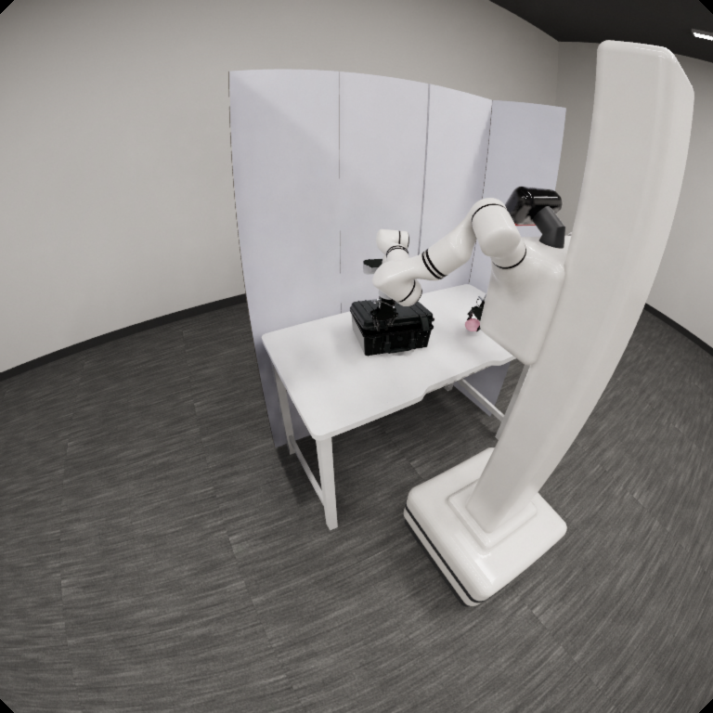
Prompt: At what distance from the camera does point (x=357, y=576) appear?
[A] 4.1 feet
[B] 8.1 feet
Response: [A] 4.1 feet

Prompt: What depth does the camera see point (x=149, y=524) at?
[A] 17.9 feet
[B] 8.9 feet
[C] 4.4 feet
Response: [C] 4.4 feet

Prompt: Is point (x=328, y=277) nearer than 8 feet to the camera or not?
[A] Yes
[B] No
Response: [A] Yes

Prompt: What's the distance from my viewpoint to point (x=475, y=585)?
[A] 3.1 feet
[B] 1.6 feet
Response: [A] 3.1 feet

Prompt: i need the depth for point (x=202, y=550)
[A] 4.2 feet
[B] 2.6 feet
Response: [A] 4.2 feet

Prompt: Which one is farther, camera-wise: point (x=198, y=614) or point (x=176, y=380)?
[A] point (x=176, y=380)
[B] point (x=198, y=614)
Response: [A] point (x=176, y=380)

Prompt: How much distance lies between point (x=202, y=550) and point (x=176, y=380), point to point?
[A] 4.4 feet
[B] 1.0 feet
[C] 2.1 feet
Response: [A] 4.4 feet

